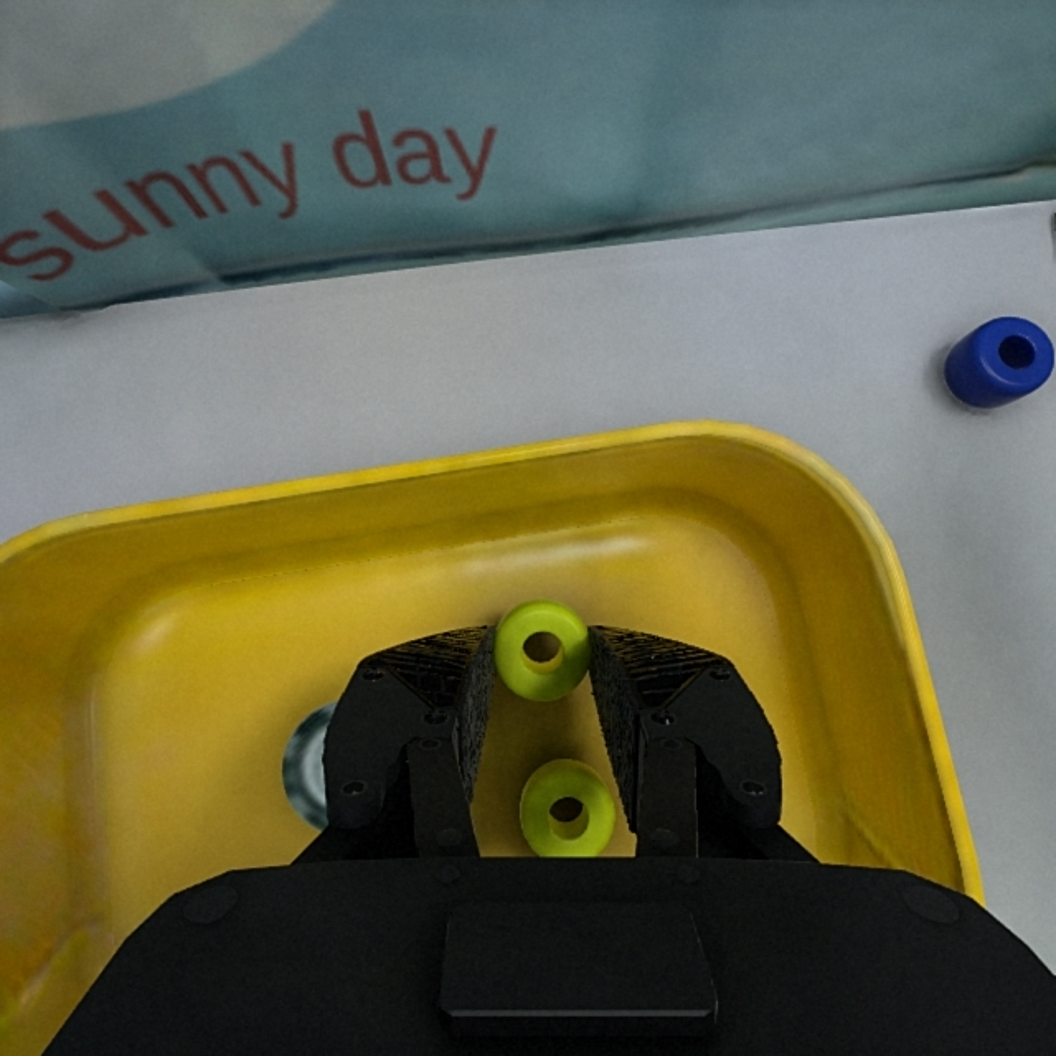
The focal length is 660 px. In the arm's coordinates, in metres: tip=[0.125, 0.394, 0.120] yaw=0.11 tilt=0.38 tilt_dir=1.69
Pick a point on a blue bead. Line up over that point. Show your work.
Blue bead: pixel (997, 365)
Where the gripper would land: (540, 641)
Error right in the image ≈ 0.149 m
Error up in the image ≈ 0.088 m
Image right, in the arm's axes = (cos(yaw), sin(yaw)) = (cos(0.11), sin(0.11)) = (0.994, 0.110)
Image up, in the arm's axes = (-sin(yaw), cos(yaw)) = (-0.110, 0.994)
Move = error right × image right + error up × image up = 0.149 × (0.994, 0.110) + 0.088 × (-0.110, 0.994) = (0.138, 0.104) m
Goal = tip + move = (0.125, 0.394) + (0.138, 0.104) = (0.263, 0.498) m
Length of the move = √(0.138² + 0.104²) = 0.173 m
Lined up before moving (within 0.02 m)? 0.173 ≥ 0.02, so no
